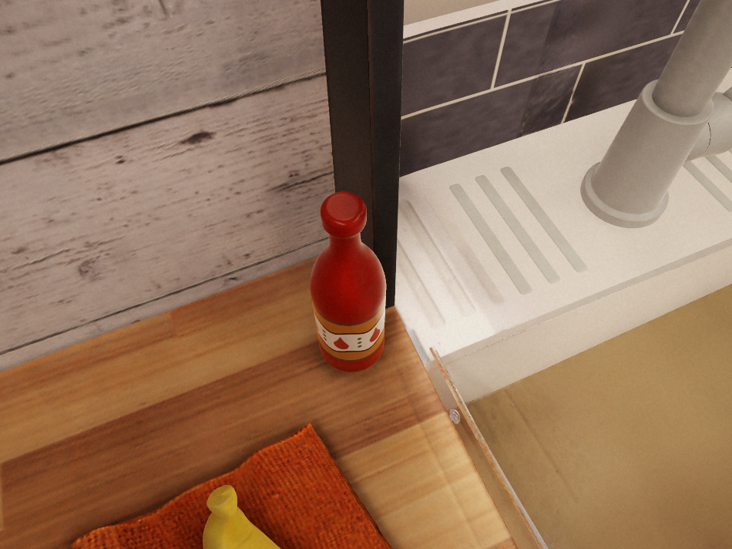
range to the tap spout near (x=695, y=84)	25.3 cm
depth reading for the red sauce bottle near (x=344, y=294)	21.6 cm
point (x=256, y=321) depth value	29.2 cm
